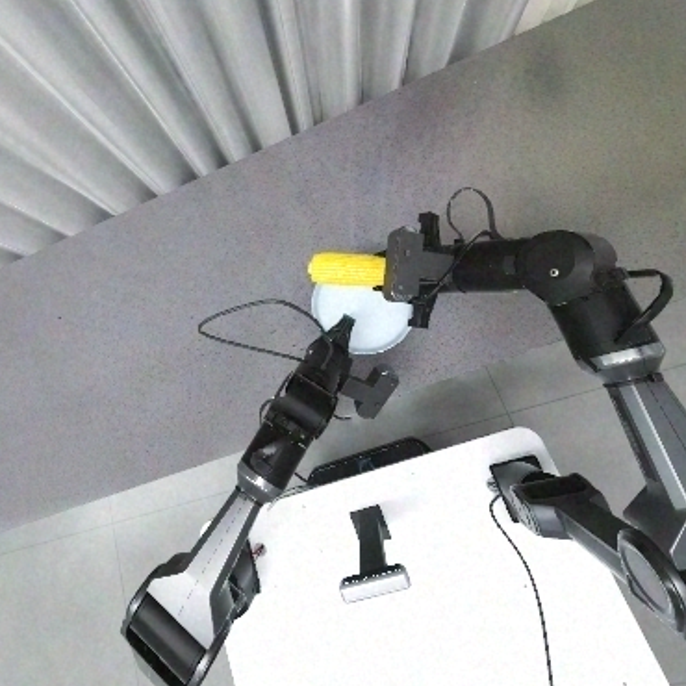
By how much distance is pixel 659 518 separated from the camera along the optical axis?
0.36 meters

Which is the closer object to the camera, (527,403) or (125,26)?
(125,26)

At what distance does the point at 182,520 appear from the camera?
4.914 ft

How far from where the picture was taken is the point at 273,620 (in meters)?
0.77

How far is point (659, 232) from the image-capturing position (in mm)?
725

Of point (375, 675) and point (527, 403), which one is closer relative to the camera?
point (375, 675)

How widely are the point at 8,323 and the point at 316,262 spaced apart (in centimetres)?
76.8

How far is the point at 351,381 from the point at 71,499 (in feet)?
2.07

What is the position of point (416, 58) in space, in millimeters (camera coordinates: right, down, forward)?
(139, -602, 769)

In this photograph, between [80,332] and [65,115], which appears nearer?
[65,115]

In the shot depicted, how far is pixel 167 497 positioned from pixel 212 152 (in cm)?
137.2

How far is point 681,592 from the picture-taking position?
35.1 cm

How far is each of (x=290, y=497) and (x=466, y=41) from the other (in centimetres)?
100.0

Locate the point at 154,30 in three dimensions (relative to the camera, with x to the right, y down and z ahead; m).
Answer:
(-0.294, -0.491, 0.476)

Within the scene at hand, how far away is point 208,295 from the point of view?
72.3 centimetres

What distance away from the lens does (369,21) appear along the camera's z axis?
63.6cm

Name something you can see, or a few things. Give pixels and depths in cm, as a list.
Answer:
- yellow corn [364,277]: 52.8 cm

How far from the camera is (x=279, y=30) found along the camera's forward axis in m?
0.52
